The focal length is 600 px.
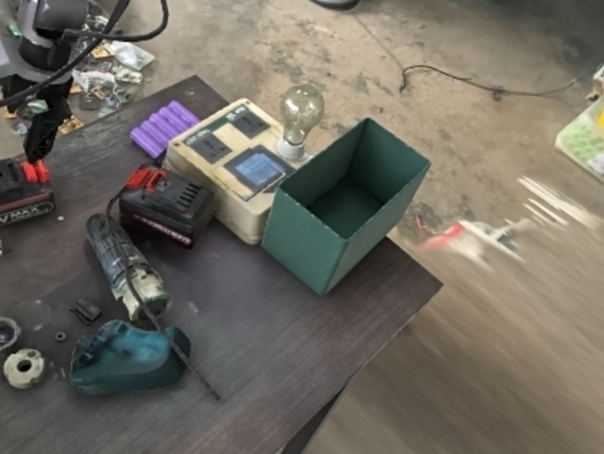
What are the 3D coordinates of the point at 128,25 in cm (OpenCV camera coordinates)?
(-63.1, -73.2, 220.2)

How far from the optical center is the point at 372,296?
2.645 ft

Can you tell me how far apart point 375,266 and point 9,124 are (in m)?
1.433

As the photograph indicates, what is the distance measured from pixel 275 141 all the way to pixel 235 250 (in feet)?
0.564

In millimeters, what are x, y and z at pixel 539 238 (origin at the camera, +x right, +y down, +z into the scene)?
(784, 38, 1986)

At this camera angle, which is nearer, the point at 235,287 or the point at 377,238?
the point at 235,287

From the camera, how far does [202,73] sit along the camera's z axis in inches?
83.86

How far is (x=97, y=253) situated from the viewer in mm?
729

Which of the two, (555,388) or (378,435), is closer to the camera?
(378,435)

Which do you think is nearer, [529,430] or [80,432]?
[80,432]

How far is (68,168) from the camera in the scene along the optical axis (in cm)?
83.0

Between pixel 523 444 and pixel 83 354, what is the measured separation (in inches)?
49.61

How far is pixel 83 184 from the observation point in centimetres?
81.9

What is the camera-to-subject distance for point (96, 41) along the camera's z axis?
606mm

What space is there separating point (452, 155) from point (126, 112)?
1.467 meters

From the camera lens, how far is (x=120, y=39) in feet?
1.917

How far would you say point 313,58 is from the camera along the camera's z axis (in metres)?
2.309
